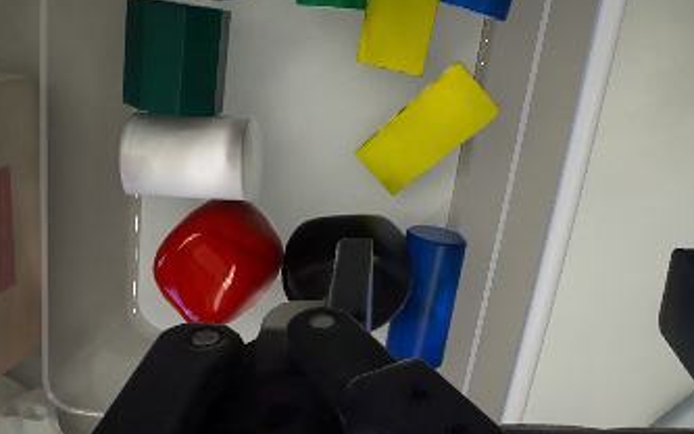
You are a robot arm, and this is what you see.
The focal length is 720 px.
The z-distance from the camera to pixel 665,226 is 33.3 cm.
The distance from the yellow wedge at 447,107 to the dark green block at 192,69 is 10.5 cm.
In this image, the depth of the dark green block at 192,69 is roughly 29.9 cm.
